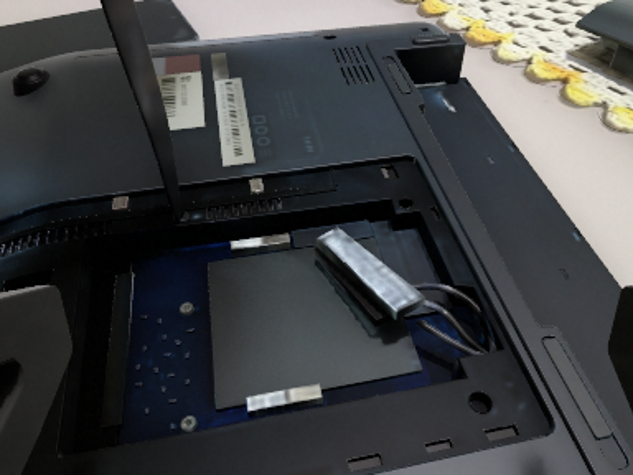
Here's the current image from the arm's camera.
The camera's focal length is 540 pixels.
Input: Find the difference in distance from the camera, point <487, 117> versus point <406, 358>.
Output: 10.3 centimetres.
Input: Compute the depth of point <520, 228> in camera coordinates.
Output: 20.5 centimetres.
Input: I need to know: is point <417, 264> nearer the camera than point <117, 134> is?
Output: Yes.
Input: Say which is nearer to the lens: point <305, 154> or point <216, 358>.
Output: Point <216, 358>.
